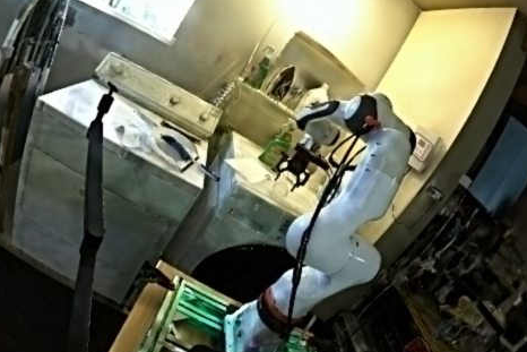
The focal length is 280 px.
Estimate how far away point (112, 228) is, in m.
1.074
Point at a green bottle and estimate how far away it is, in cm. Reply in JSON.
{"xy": [285, 140], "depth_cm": 137.6}
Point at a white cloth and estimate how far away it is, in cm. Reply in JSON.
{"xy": [252, 174], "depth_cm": 117.0}
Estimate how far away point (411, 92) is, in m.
1.415
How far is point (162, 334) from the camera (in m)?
0.526
